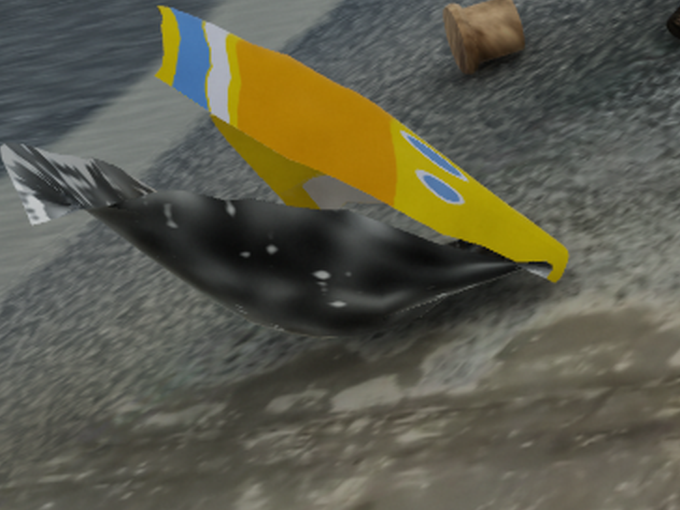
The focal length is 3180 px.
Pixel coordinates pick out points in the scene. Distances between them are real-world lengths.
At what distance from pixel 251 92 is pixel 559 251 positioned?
100 millimetres

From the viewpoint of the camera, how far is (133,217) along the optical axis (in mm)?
827

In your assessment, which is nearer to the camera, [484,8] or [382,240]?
[382,240]

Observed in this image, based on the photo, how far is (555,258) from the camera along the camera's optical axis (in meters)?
0.870

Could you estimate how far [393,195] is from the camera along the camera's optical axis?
0.850 metres

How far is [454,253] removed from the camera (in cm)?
85.5

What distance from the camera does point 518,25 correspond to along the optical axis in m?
1.052

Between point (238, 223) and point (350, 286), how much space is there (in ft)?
0.131

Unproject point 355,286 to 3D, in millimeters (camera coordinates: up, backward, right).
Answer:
(-8, -850, 4)

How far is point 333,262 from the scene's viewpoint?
33.20 inches

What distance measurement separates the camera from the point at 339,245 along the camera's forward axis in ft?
2.765

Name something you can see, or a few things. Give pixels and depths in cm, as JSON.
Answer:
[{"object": "beige plug", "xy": [469, 40], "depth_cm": 104.6}, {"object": "torn yellow packet", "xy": [256, 247], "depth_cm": 83.5}]

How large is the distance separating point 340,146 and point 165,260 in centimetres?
5.5

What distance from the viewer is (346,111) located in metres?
0.851

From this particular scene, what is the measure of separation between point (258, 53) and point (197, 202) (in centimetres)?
4.8

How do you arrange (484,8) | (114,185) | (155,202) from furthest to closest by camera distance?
1. (484,8)
2. (114,185)
3. (155,202)

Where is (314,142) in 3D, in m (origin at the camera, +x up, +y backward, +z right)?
(0.030, -0.840, -0.007)

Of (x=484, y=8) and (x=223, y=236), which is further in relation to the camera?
(x=484, y=8)
